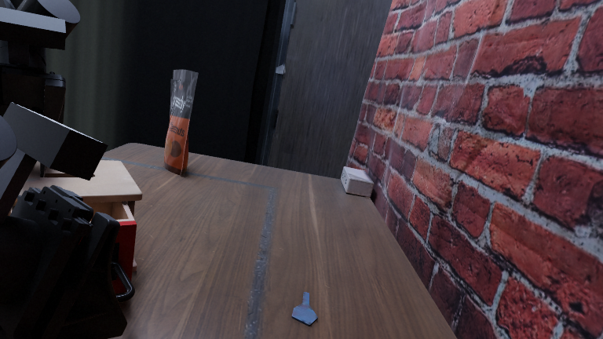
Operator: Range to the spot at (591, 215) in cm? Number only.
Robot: 32.7
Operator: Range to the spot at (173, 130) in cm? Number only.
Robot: 91.7
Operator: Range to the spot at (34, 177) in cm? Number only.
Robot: 44.9
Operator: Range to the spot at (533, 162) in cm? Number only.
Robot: 41.0
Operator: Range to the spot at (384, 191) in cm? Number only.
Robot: 94.5
